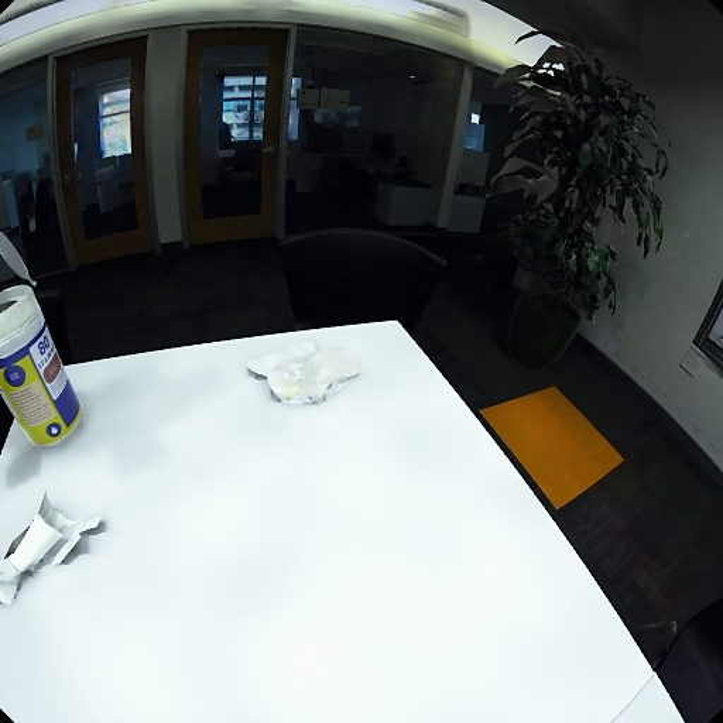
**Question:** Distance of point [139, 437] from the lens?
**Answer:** Point [139, 437] appears at a camera distance of 40.1 cm.

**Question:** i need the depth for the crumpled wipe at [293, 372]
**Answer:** The distance from the camera to the crumpled wipe at [293, 372] is 51.0 cm.

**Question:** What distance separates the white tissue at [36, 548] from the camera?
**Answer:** From the look of it, the white tissue at [36, 548] is 21.6 cm from the camera.

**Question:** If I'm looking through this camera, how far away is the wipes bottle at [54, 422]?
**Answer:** Along the camera's viewing axis, the wipes bottle at [54, 422] is 33.6 cm out.

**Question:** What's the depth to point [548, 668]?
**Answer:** Point [548, 668] appears at a camera distance of 21.4 cm.

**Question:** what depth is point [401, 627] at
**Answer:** From where the picture was taken, point [401, 627] is about 26.2 cm away.

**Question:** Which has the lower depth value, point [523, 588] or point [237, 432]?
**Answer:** When point [523, 588] and point [237, 432] are compared by distance to the camera, the closer is point [523, 588].

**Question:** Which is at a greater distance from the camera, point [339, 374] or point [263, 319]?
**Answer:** Checking point [339, 374] against point [263, 319], the farther from the camera turns out to be point [263, 319].

